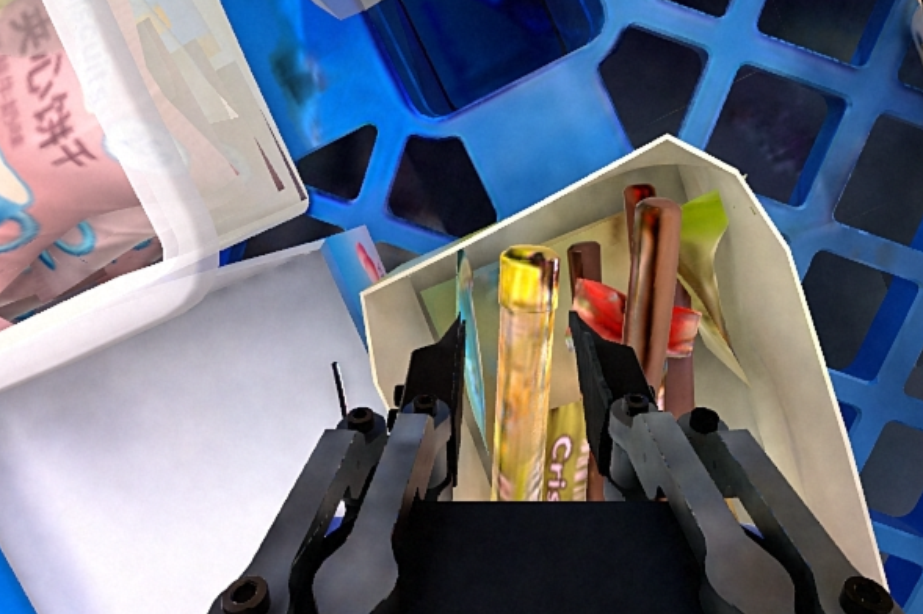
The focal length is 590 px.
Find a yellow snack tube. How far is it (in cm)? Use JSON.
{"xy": [513, 458], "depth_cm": 26.0}
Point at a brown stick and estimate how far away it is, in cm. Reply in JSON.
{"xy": [647, 259], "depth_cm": 21.9}
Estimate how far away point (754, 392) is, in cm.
28.6
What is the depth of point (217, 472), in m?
0.321
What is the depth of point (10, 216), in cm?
19.0
